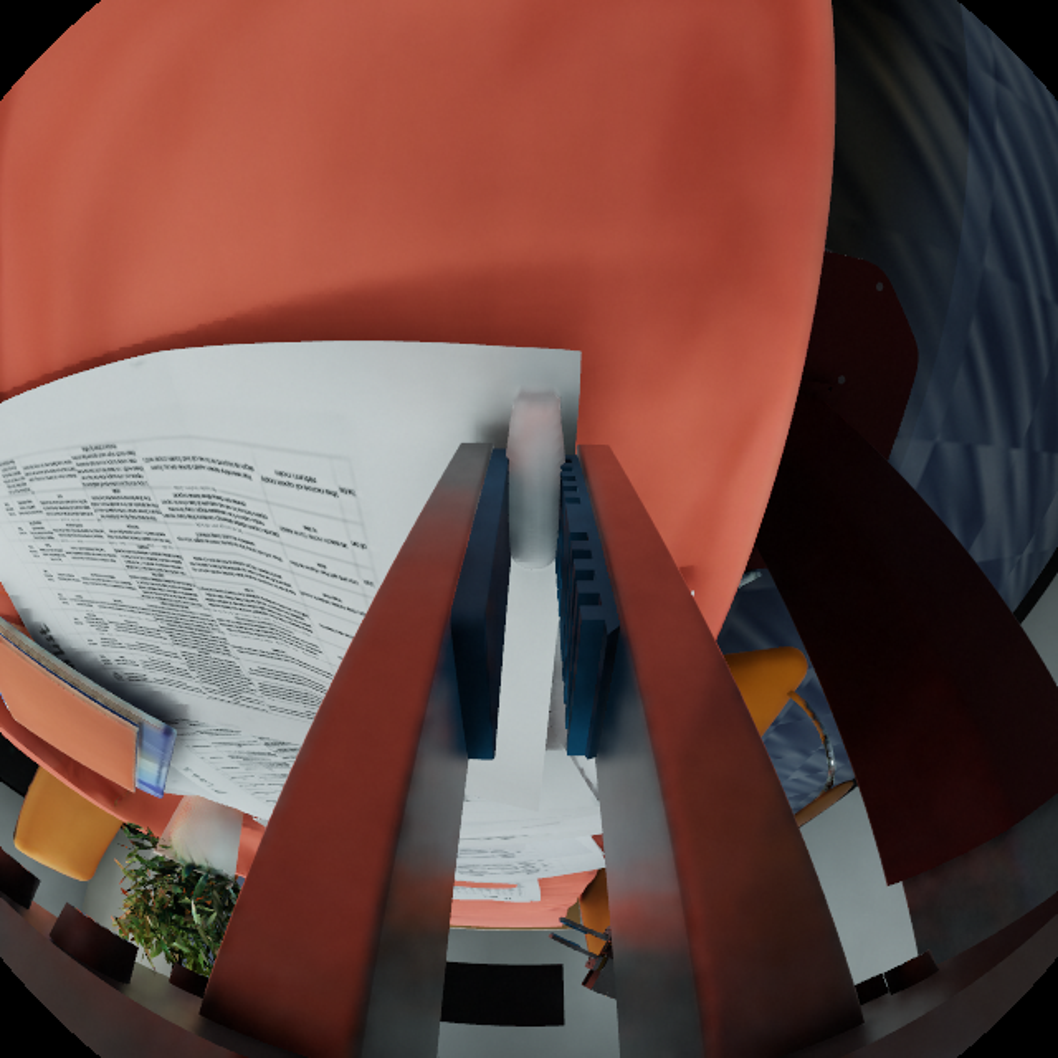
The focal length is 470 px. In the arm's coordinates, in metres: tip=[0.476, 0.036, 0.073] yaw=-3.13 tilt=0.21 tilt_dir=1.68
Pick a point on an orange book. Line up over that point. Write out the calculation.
Orange book: pixel (65, 731)
Spot straight below the gripper: (531, 400)
Gap right in the image ~ -0.346 m
Gap up in the image ~ -0.198 m
Image right, in the arm's axes = (cos(yaw), sin(yaw)) = (cos(-3.13), sin(-3.13)) = (-1.000, -0.012)
Image up, in the arm's axes = (-sin(yaw), cos(yaw)) = (0.012, -1.000)
Move = gap right * image right + gap up * image up = -0.346 * (-1.000, -0.012) + (-0.198) * (0.012, -1.000) = (0.344, 0.202) m
Goal = tip + move = (0.476, 0.036) + (0.344, 0.202) = (0.820, 0.238) m
Length of the move = sqrt(0.344**2 + 0.202**2) = 0.399 m
Lined up before moving (within 0.02 m)? 0.399 >= 0.02, so no
